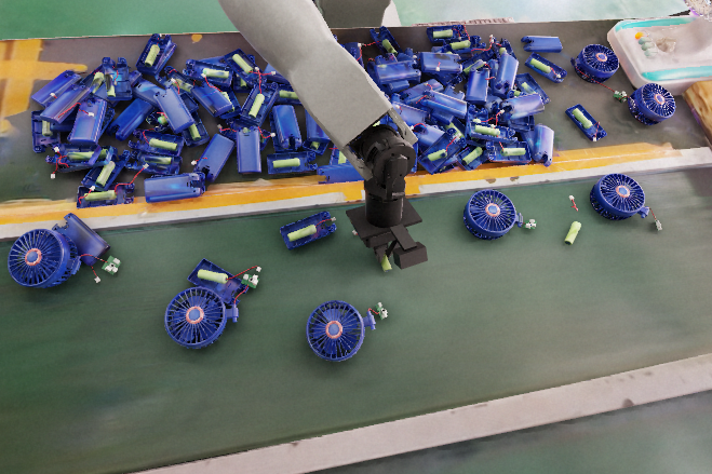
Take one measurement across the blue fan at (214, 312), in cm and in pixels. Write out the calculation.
Physical size ~ 7.2 cm
Endpoints: (208, 288), (220, 335)
Size in the image = sqrt((220 - 208)**2 + (335 - 288)**2) = 49 px
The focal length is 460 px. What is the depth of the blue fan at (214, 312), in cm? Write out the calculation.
Depth = focal length * physical size / size in the image = 460 * 7.2 / 49 = 67.6 cm
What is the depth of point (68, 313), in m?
0.694
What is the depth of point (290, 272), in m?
0.762
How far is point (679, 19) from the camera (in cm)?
109.2
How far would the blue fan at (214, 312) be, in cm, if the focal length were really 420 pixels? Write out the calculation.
Depth = focal length * physical size / size in the image = 420 * 7.2 / 49 = 61.7 cm
